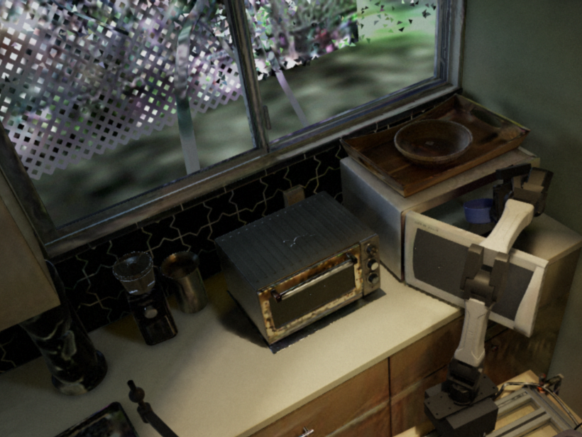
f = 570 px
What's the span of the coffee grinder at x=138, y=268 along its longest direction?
30 cm
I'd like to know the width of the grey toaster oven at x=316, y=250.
50 cm
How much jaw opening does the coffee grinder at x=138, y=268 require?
11 cm
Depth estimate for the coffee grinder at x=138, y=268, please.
174 cm
